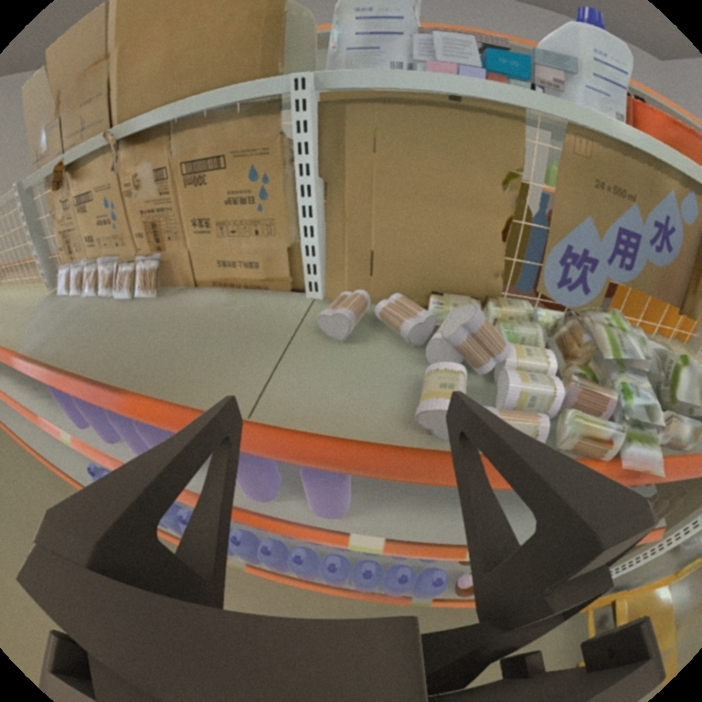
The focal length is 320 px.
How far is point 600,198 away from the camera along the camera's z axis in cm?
34.5

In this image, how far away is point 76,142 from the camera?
40.6 cm

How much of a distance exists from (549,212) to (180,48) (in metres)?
0.804

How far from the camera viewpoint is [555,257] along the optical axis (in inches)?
16.45

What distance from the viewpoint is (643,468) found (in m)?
0.244

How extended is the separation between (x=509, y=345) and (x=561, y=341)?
118 millimetres

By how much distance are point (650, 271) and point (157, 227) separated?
0.943m

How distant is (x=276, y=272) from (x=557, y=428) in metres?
0.504

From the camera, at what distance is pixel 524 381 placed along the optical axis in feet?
1.046

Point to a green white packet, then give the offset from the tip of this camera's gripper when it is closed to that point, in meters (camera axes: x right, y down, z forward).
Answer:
[602,324], offset (0.338, -0.056, 0.218)

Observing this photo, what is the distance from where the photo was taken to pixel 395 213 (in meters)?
0.440

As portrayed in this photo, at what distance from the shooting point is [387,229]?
0.457 meters

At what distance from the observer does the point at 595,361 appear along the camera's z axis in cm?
39.0

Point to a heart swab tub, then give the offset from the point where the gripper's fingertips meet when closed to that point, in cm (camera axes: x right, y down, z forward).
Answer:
(356, 301), offset (1.0, -9.1, 33.6)

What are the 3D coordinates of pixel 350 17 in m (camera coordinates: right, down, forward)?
(-0.001, -0.557, 0.319)

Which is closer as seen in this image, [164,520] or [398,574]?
[398,574]

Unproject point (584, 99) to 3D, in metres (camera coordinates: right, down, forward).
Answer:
(0.405, -0.436, 0.315)

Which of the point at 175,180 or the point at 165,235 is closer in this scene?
the point at 175,180

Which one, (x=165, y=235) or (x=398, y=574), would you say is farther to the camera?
(x=398, y=574)

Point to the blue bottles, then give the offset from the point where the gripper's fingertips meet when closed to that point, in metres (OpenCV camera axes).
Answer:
[311,558], offset (-0.105, 0.541, 0.618)
